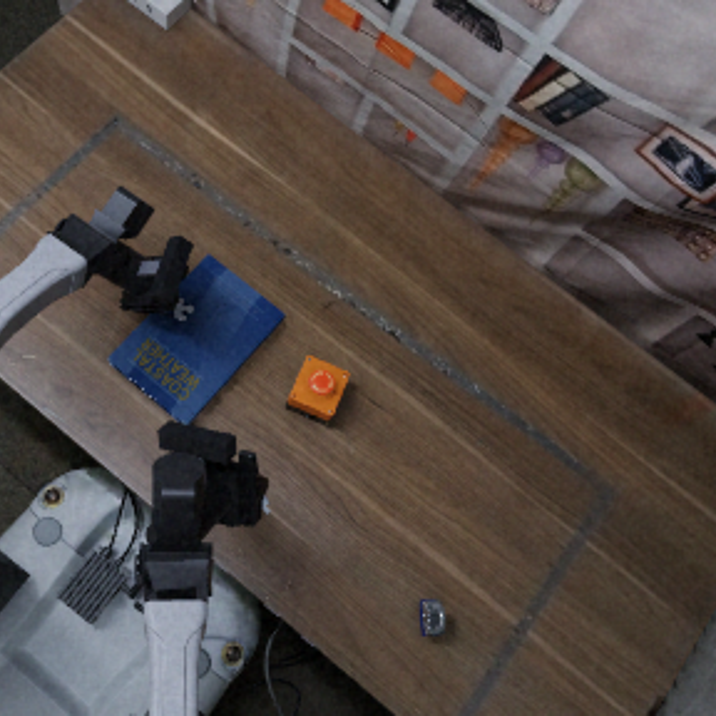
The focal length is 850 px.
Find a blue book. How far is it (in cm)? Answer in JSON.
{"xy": [165, 354], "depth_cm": 132.8}
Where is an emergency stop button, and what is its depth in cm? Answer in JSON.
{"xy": [324, 379], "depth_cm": 127.8}
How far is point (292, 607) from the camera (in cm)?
124.9
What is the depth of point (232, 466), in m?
1.01
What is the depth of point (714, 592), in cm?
132.0
